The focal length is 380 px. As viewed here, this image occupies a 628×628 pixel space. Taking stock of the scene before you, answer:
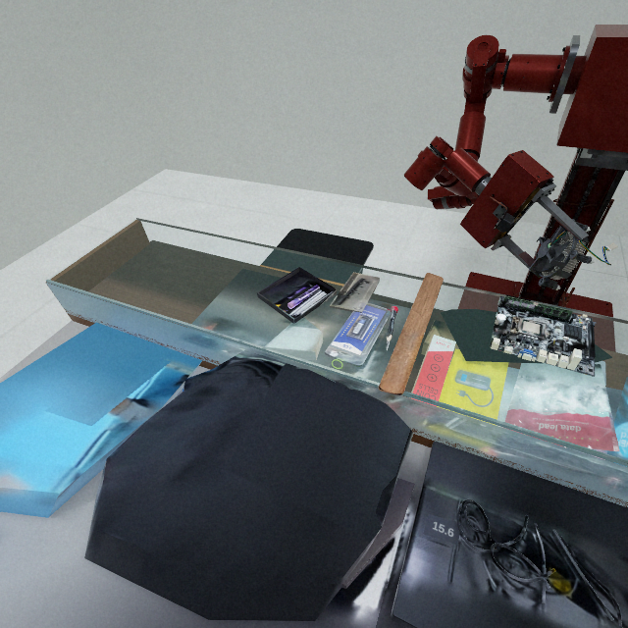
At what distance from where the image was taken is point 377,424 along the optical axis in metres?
0.69

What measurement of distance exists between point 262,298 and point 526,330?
58.5 cm

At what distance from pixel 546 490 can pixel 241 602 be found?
1.799 feet

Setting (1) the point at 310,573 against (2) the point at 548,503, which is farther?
(2) the point at 548,503

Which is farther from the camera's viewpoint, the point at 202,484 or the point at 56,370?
the point at 56,370

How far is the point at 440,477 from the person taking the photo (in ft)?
2.32

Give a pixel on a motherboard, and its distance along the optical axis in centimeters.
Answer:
(560, 343), 77.3 centimeters

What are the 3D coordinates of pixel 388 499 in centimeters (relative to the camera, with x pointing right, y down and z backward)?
(12.4, 31.0, -63.7)

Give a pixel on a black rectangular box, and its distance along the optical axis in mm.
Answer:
(436, 550), 623 mm

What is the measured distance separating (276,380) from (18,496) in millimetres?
523

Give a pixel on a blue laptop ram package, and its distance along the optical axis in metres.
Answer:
(371, 322), 0.845 metres

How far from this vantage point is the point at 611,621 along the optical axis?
546mm

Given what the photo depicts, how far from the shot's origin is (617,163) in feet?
3.64

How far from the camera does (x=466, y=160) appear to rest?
72.7cm

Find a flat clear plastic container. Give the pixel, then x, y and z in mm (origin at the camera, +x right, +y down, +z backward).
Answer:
[356,286], at (104, -68, -931)

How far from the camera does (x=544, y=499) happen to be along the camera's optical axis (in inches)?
26.31

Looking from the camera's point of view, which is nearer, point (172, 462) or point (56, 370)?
point (172, 462)

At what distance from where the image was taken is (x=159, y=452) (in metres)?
0.70

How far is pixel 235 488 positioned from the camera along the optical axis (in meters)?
0.65

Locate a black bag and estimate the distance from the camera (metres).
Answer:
(218,492), 0.648 metres

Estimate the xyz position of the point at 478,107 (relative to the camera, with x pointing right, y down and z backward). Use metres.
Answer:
(0.447, -0.562, -1.039)

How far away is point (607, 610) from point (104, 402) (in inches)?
37.49
